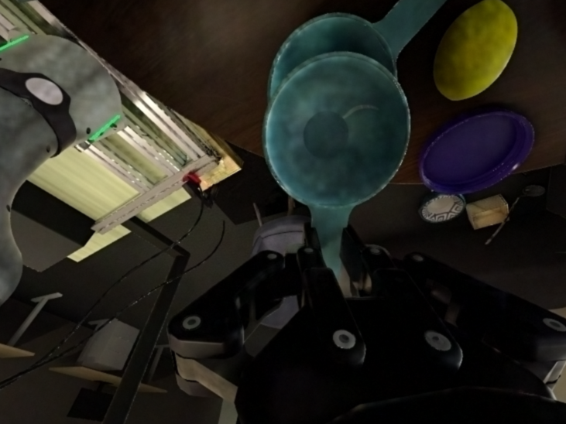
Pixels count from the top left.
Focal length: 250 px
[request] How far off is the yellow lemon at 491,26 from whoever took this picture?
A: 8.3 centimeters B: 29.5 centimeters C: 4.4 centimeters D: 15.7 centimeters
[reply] D: 15.7 centimeters
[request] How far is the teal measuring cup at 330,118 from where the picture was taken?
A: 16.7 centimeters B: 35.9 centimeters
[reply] A: 16.7 centimeters
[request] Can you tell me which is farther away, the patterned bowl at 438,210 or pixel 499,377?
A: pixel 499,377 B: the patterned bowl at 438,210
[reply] B: the patterned bowl at 438,210
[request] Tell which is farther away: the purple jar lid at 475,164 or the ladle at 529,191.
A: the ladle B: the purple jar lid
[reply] A: the ladle
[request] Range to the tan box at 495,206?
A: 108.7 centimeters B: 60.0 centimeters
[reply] A: 108.7 centimeters
